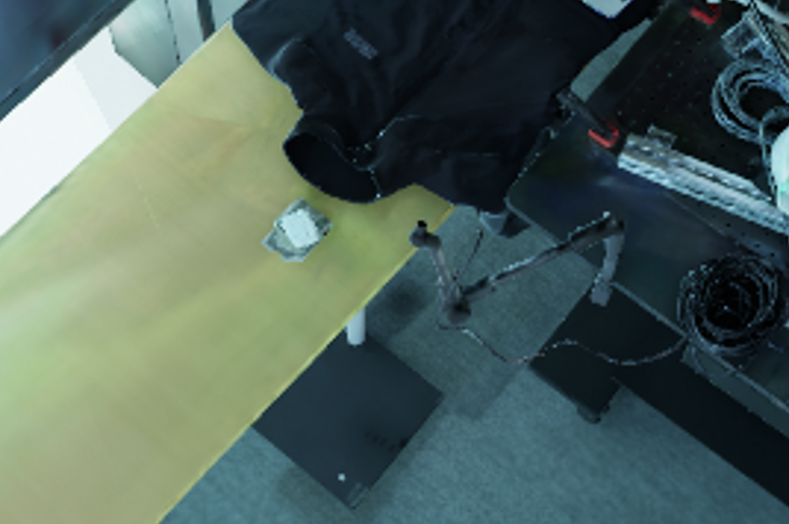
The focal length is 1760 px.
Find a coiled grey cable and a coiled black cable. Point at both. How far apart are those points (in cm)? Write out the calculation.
Coiled grey cable: pixel (763, 133), depth ≈ 255.3 cm
Coiled black cable: pixel (702, 272), depth ≈ 247.0 cm
Offset across the image ≈ 21.8 cm
Depth offset = 255.3 - 247.0 = 8.3 cm
Straight-line distance = √(offset across the image² + depth offset²) = √(21.8² + 8.3²) = 23.3 cm
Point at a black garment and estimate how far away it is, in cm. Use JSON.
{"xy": [401, 45], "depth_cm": 264.3}
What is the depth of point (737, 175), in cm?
255.7
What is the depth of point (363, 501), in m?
3.058
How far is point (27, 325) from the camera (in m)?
2.437
